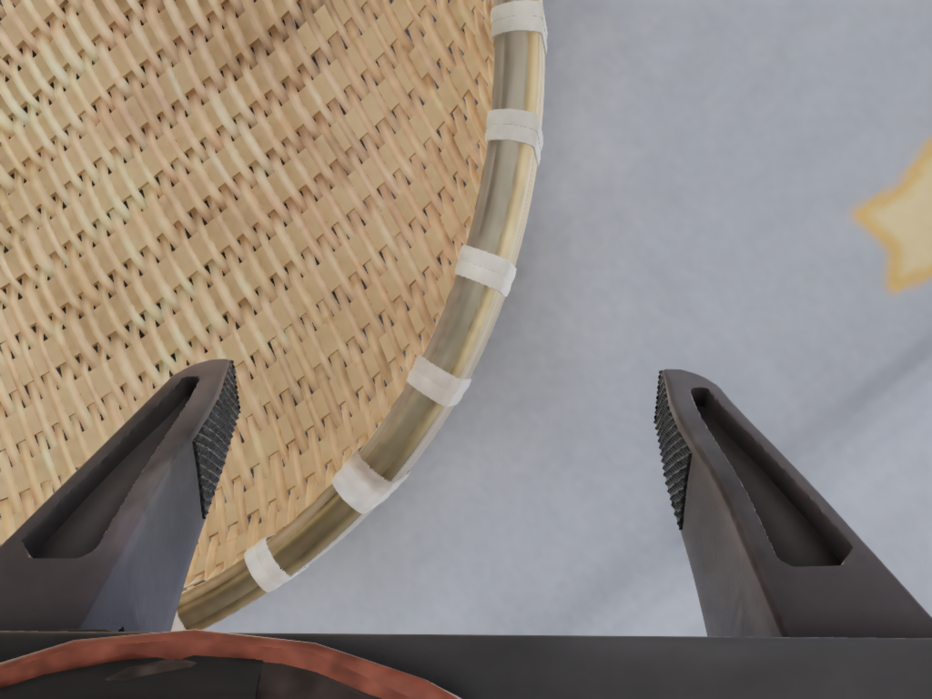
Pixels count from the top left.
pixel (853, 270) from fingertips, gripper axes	Right by 10.0cm / down by 2.0cm / forward by 9.0cm
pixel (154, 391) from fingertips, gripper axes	Left by 8.9cm / down by 7.1cm / forward by 11.4cm
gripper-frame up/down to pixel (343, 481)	Down by 3.8cm
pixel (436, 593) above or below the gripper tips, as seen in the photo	Below
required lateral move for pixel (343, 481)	Left
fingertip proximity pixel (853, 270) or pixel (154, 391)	Pixel (853, 270)
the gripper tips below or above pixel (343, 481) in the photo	Above
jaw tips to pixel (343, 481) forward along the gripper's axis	2.8cm
